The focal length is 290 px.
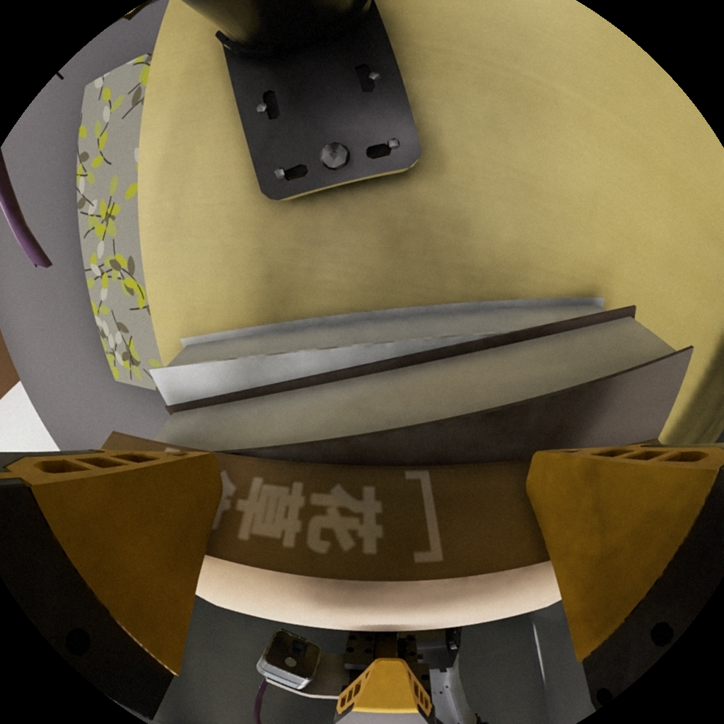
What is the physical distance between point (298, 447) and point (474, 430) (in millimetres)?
56

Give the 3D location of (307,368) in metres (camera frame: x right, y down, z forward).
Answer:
(-0.024, 0.003, 0.125)

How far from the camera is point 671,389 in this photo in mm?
72

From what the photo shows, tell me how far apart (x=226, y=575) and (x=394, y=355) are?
0.11 meters

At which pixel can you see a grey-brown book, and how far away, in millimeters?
(581,364), 87 millimeters

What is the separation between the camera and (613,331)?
0.312 feet

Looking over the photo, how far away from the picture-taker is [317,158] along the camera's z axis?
0.10 metres

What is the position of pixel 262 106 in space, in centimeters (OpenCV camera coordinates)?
(-4.1, -10.6, 8.2)

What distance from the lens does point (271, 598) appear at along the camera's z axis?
0.287ft

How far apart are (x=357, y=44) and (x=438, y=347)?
0.14 metres

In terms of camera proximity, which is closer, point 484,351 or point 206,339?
point 484,351

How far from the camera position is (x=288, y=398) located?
0.13m

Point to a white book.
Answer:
(370, 340)

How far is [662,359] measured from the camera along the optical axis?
65mm

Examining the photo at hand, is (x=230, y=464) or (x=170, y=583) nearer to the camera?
(x=170, y=583)

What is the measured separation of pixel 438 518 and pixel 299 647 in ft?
0.70

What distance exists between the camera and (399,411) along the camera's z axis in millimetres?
99

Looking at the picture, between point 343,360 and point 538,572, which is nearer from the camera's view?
point 538,572

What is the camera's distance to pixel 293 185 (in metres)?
0.10
